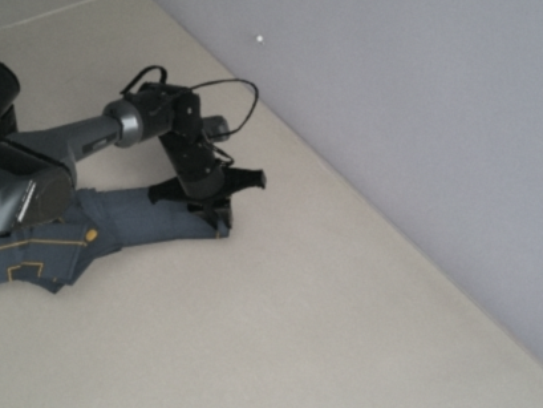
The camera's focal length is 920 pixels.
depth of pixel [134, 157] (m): 1.445
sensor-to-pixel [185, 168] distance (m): 1.188
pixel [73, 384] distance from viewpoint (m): 1.122
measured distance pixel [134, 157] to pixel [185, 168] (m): 0.279
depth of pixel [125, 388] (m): 1.116
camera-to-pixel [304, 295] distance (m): 1.220
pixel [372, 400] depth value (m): 1.094
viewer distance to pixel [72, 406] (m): 1.099
